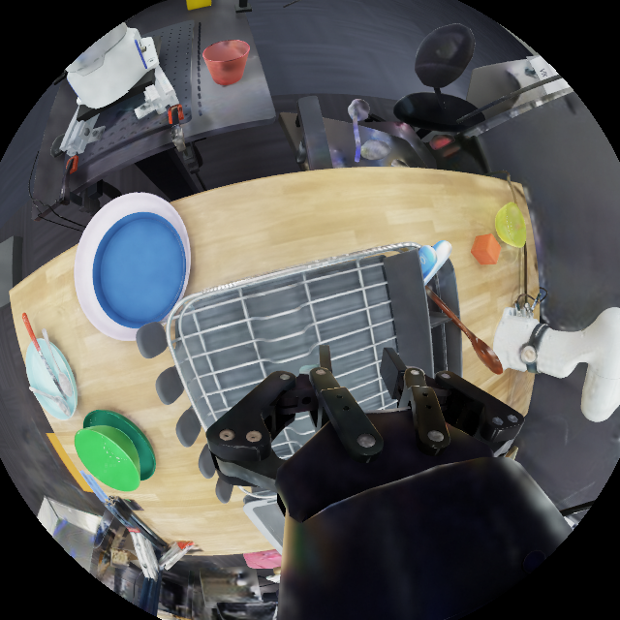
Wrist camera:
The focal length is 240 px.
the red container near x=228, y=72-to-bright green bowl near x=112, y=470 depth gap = 4.1 centimeters
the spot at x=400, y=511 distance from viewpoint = 2.8 centimeters
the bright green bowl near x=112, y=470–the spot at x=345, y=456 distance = 56.8 centimeters
